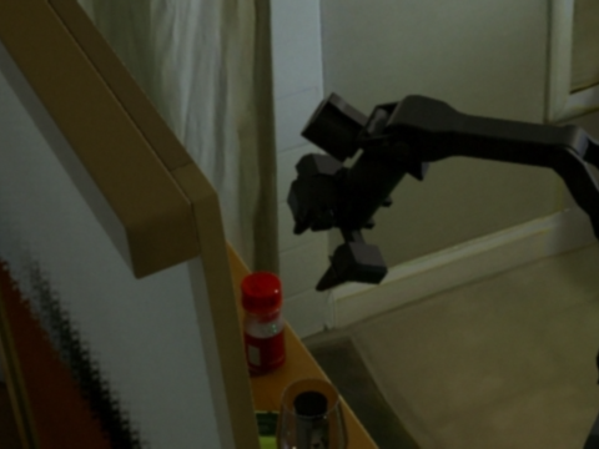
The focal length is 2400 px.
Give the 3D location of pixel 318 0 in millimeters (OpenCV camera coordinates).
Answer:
(33, -381, 4075)

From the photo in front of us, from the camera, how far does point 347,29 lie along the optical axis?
413.7cm

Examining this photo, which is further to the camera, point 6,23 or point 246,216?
point 246,216

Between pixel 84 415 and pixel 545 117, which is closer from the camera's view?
pixel 84 415

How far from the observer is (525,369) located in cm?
440.5

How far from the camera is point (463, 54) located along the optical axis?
428.6 cm

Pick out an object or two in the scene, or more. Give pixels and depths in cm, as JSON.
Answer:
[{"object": "red lid seasoning bottle", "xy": [263, 343], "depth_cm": 306.7}]

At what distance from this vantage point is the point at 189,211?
1.639 meters

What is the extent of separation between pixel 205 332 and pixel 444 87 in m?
2.609

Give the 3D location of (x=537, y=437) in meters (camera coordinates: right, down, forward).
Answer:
(0.423, 0.379, 4.265)

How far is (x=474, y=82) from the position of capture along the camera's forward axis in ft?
14.228

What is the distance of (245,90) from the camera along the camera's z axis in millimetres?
3898

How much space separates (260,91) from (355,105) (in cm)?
38.6

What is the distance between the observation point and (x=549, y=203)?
4598mm

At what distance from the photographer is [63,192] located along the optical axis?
2.119 metres

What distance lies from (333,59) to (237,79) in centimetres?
32.1

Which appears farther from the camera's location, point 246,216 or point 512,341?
point 512,341

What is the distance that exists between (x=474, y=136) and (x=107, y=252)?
31.99 inches
